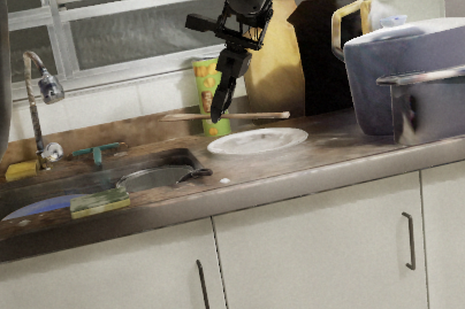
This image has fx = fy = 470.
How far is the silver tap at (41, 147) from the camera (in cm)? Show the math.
Real span ≈ 17.4 cm
Edges: (36, 105), (45, 170)
Apparent span = √((45 − 36)² + (170 − 105)²) = 66 px
Distance from the camera = focal length × real span / apparent span = 470 × 17.4 / 66 = 123.9 cm
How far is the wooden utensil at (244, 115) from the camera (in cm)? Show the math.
Real span ≈ 15.9 cm
Edges: (220, 117), (289, 114)
Apparent span = √((289 − 220)² + (117 − 114)²) = 69 px
Distance from the camera = focal length × real span / apparent span = 470 × 15.9 / 69 = 108.3 cm
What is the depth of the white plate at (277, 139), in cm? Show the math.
Real span ≈ 22.1 cm
Edges: (207, 148), (307, 136)
Apparent span = √((307 − 207)² + (148 − 136)²) = 101 px
Distance from the camera = focal length × real span / apparent span = 470 × 22.1 / 101 = 102.8 cm
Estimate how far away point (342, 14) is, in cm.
123.7
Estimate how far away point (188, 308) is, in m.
0.879
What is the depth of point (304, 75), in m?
1.301
